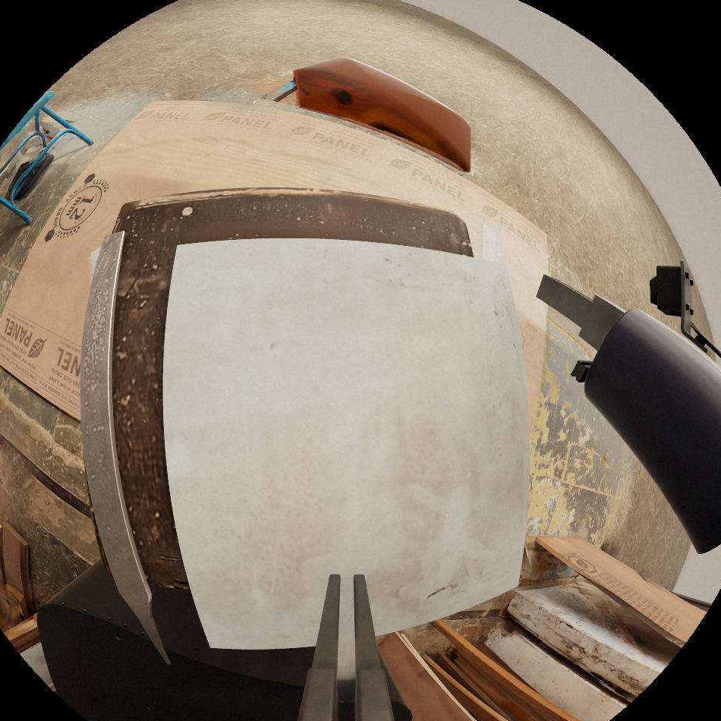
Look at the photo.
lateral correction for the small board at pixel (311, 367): left
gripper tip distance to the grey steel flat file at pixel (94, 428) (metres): 0.177
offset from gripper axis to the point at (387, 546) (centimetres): 2.4 to the right, then 1.8 down
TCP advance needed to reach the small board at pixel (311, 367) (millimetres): 67
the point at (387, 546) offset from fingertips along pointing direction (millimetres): 59
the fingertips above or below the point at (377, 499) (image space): below
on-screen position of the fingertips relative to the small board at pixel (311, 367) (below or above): below
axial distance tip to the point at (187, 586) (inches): 1.7
